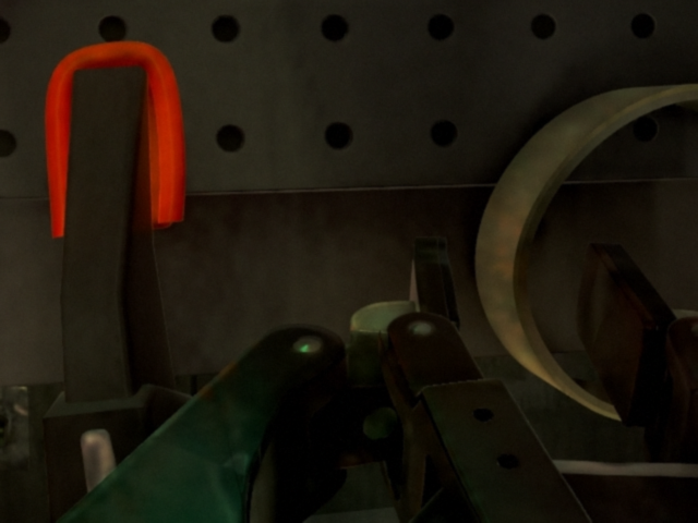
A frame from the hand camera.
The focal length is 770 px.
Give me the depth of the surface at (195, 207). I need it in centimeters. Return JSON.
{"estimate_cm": 19.5}
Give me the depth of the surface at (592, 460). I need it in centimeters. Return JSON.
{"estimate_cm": 109.8}
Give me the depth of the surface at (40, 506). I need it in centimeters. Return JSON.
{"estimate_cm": 101.3}
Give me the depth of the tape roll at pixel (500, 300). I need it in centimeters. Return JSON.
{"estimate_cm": 18.4}
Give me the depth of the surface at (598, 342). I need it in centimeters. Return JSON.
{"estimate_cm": 15.6}
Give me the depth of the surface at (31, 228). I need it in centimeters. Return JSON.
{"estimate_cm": 19.0}
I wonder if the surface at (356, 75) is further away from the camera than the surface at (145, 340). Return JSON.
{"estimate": true}
